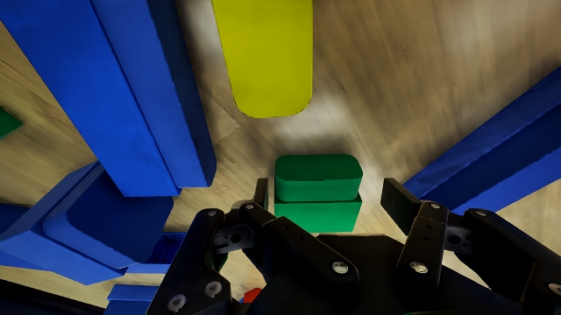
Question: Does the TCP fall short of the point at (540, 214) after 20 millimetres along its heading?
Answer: yes

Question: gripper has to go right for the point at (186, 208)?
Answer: no

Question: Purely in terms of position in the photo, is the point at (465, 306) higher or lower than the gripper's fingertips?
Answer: lower

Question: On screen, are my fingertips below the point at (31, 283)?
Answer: no

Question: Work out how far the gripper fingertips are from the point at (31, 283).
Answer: approx. 437 millimetres

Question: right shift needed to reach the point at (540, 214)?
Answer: yes

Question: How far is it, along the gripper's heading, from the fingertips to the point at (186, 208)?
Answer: approx. 23 millimetres

